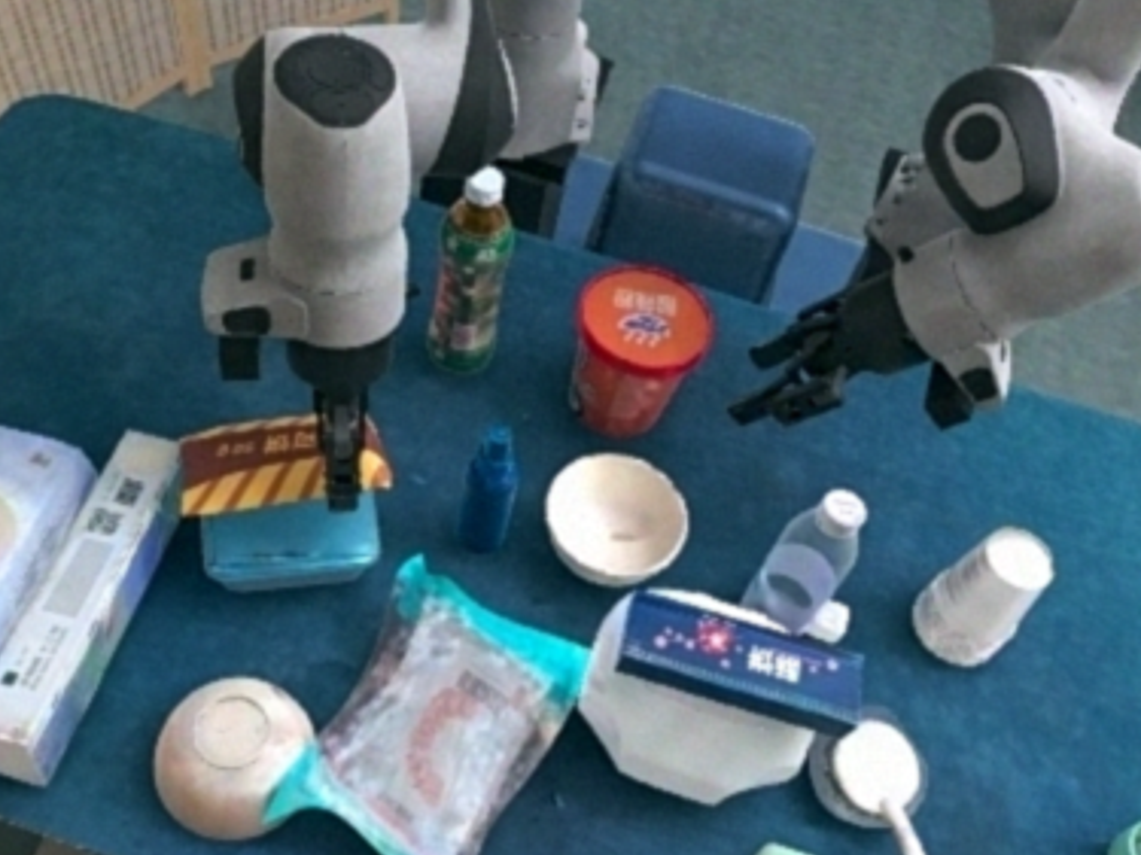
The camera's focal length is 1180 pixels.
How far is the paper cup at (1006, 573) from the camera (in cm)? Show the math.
Actual size ≈ 10.2 cm
Opposite edges: (949, 631), (1040, 540)
Size in the image = √((1040 − 949)² + (631 − 540)²) = 129 px
Depth = focal length × actual size / size in the image = 1180 × 10.2 / 129 = 93.3 cm
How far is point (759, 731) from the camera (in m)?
0.826
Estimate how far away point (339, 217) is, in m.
0.690
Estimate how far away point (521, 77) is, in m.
1.192
